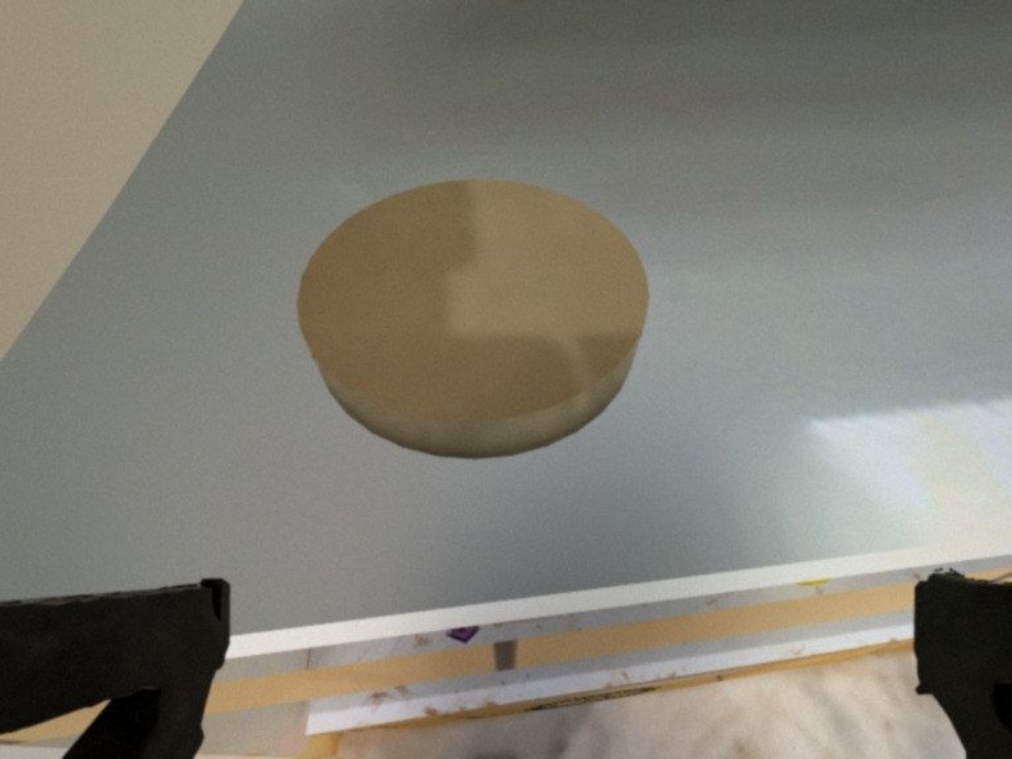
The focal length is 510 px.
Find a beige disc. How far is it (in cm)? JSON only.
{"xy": [527, 299], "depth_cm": 14.3}
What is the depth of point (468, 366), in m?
0.129
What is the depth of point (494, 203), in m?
0.170
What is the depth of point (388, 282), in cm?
14.7
